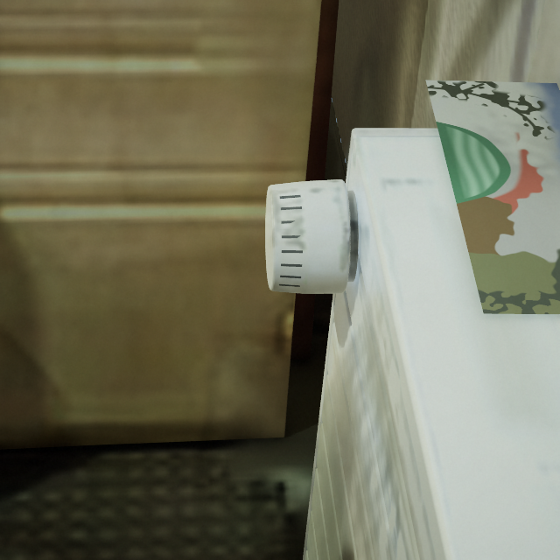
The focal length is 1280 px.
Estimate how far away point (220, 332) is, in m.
1.239
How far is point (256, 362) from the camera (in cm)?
127.1
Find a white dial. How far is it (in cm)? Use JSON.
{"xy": [300, 219], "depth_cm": 65.8}
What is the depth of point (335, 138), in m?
1.604
